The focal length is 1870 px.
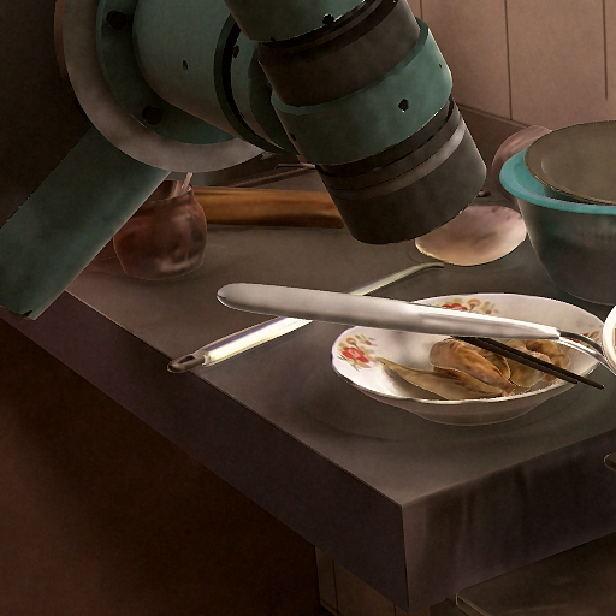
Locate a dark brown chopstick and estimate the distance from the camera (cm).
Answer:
(542, 362), 129.3 cm

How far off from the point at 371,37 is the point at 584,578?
0.52 m

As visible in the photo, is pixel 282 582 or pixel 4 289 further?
pixel 282 582

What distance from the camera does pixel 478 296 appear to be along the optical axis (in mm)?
1436

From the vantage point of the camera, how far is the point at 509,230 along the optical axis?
64.88 inches

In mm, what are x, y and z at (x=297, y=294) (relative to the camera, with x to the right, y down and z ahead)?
(-6, -9, 1158)

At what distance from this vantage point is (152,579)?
245.4 centimetres

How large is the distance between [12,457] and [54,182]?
1.25 m

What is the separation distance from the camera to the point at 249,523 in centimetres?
250.9

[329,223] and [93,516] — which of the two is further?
[93,516]

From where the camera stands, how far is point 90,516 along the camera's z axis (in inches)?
93.73

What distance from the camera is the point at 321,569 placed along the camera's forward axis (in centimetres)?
261.2

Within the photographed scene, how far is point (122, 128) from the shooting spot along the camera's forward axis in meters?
1.05

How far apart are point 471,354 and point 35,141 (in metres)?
0.39

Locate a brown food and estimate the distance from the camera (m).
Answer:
[450, 357], 1.337 m

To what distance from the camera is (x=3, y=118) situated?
3.529ft

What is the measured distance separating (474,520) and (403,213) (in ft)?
1.36

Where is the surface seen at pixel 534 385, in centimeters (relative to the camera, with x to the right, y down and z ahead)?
(16.4, 5.6, 135.4)

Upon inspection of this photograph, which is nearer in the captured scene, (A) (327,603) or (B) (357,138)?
(B) (357,138)
